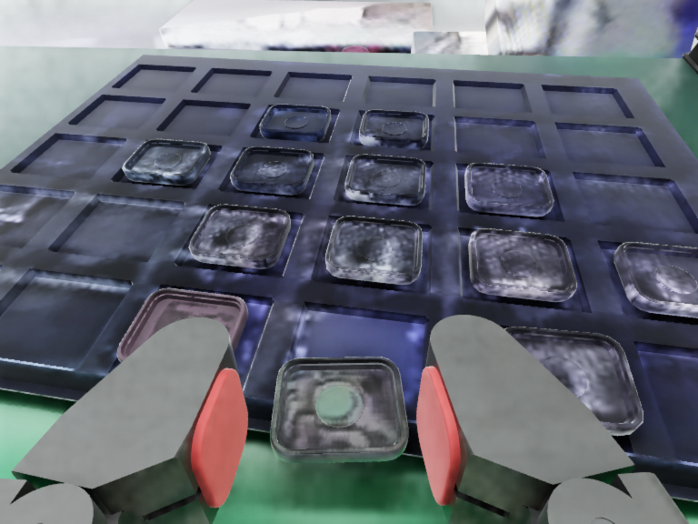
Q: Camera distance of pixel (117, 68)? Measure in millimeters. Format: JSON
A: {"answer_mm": 406}
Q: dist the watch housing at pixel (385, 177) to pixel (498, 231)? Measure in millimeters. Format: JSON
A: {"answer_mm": 77}
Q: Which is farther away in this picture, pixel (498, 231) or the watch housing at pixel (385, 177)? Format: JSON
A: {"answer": "watch housing at pixel (385, 177)"}
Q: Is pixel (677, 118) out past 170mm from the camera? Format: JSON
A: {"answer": true}
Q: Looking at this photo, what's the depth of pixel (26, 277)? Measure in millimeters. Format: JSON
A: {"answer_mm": 202}
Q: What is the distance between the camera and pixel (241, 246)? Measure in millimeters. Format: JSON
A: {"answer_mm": 210}
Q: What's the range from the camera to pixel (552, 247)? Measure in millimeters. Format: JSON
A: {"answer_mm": 205}
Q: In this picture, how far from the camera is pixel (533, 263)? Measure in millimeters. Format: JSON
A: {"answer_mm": 198}
